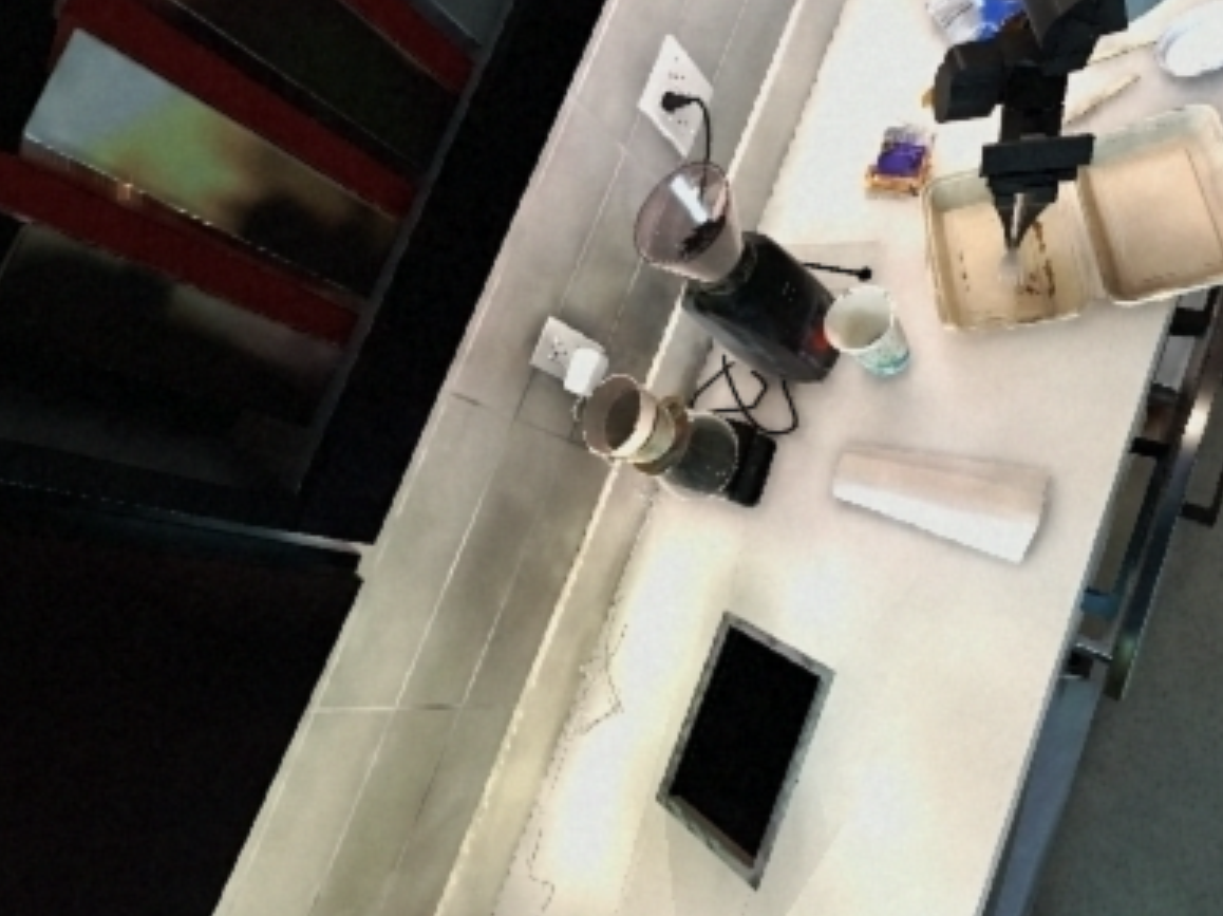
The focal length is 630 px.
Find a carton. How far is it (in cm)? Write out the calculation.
Location: (121, 296)
Opposite edges: (142, 379), (181, 282)
Apparent size = √((181 - 142)² + (379 - 282)²) = 105 px
Real size ≈ 5.3 cm
Depth = focal length · real size / apparent size = 630 · 5.3 / 105 = 31.8 cm
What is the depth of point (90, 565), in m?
0.28
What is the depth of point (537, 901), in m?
0.94
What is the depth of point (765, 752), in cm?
118.9
